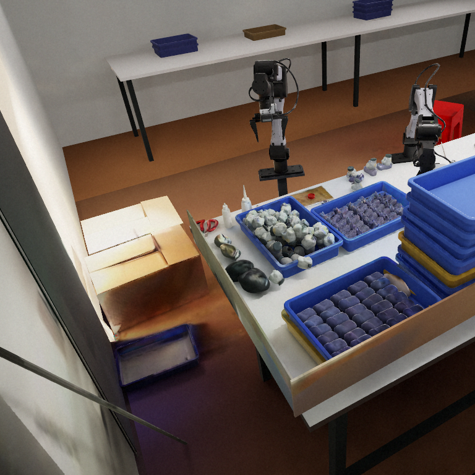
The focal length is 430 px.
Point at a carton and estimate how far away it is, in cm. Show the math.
Location: (96, 239)
Endpoints: (84, 235), (177, 213)
Size in the image = √((177 − 84)² + (235 − 213)²) = 96 px
Actual size ≈ 54.9 cm
Depth = focal length × actual size / size in the image = 430 × 54.9 / 96 = 245.9 cm
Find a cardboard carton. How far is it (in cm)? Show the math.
Location: (118, 278)
Endpoints: (96, 296), (199, 253)
Size in the image = √((199 − 96)² + (296 − 253)²) = 112 px
Actual size ≈ 55.0 cm
Depth = focal length × actual size / size in the image = 430 × 55.0 / 112 = 211.2 cm
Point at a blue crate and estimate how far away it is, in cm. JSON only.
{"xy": [142, 360], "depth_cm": 215.3}
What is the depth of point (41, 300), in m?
1.177
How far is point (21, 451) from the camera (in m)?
0.691
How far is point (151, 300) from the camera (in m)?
2.325
